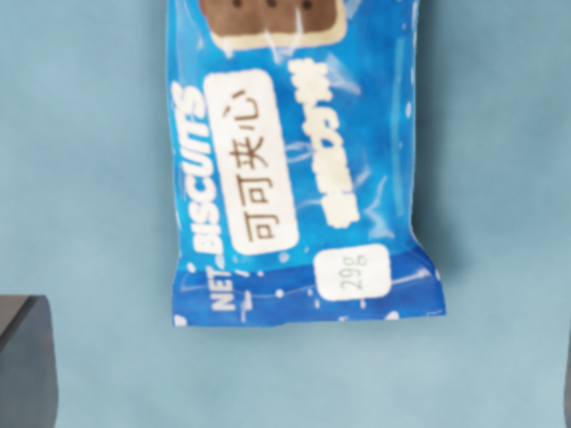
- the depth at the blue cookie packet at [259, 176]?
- 8.1 inches
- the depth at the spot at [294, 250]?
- 8.5 inches
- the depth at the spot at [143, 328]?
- 9.6 inches
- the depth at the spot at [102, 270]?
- 9.4 inches
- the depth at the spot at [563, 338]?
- 9.5 inches
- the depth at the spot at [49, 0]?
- 8.7 inches
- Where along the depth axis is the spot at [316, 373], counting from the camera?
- 9.7 inches
